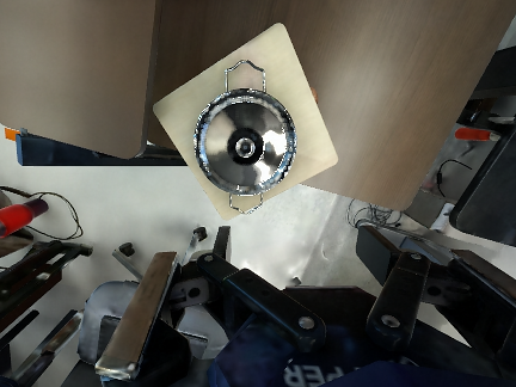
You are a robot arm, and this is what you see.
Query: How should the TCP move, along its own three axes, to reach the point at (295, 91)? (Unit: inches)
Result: Move 0.7 inches right, 3.9 inches up and 4.6 inches forward.
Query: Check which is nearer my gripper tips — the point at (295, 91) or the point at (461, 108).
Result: My pick is the point at (295, 91).
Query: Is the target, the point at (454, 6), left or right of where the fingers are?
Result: Confirmed: right.
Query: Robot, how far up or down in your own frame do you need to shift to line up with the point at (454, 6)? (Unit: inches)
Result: 8.1 inches up in the wrist view.
